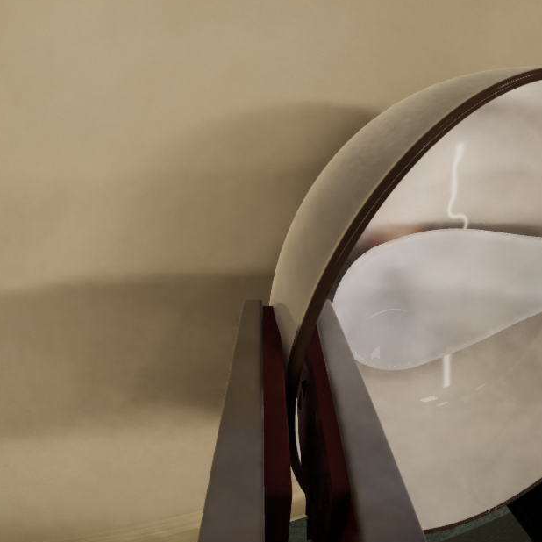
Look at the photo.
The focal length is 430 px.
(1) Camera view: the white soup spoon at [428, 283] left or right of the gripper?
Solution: Right for the white soup spoon.
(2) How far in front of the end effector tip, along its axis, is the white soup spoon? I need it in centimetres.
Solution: Something like 4.0 cm.
